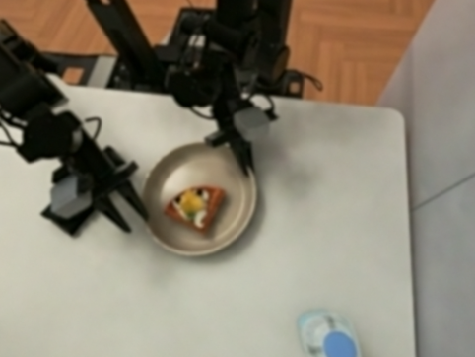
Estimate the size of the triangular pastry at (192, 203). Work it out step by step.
True size ~ 7.3 cm
Endpoints: (183, 223), (202, 185)
Size in pixels = sqrt((202 - 183)**2 + (223 - 185)**2) = 42 px
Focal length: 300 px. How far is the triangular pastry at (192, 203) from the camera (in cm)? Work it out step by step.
Depth = focal length * true size / size in pixels = 300 * 7.3 / 42 = 52.1 cm
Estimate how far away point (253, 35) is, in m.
0.446
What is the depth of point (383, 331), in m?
0.454
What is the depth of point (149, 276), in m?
0.518
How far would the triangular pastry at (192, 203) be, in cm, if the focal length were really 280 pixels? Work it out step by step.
Depth = focal length * true size / size in pixels = 280 * 7.3 / 42 = 48.7 cm
